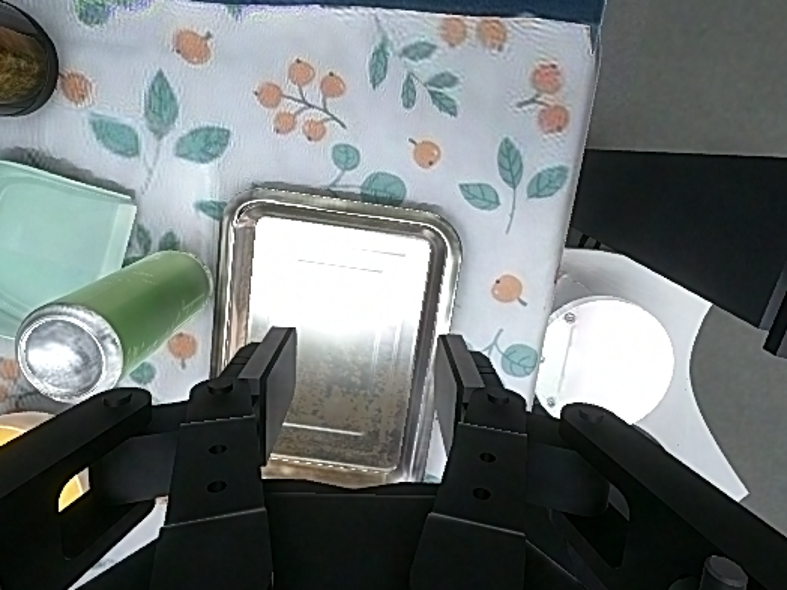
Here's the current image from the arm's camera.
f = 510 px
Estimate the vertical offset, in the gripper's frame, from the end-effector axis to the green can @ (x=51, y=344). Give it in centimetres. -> down by 4.3
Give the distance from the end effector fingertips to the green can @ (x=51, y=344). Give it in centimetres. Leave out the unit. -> 22.3
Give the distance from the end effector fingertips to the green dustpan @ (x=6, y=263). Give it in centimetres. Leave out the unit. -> 40.1
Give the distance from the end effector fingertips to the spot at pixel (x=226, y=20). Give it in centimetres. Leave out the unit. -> 30.9
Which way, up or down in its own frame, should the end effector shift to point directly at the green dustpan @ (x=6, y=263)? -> down
